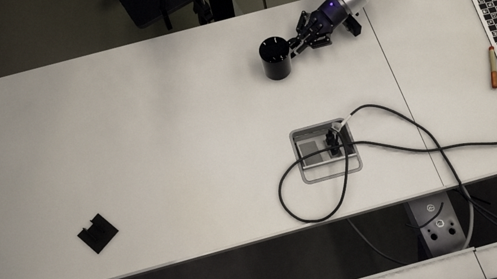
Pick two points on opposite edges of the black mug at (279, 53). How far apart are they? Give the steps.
Physical size ≈ 12.2 cm
Opposite edges: (278, 80), (280, 37)
Size in the image = √((280 − 278)² + (80 − 37)²) = 43 px
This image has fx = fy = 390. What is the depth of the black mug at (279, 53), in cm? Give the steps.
Depth = focal length × physical size ÷ size in the image = 390 × 12.2 ÷ 43 = 110.7 cm
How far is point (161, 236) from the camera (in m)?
0.986
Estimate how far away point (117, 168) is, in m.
1.061
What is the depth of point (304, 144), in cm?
110.6
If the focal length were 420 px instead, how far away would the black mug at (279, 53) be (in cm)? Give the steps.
Depth = focal length × physical size ÷ size in the image = 420 × 12.2 ÷ 43 = 119.2 cm
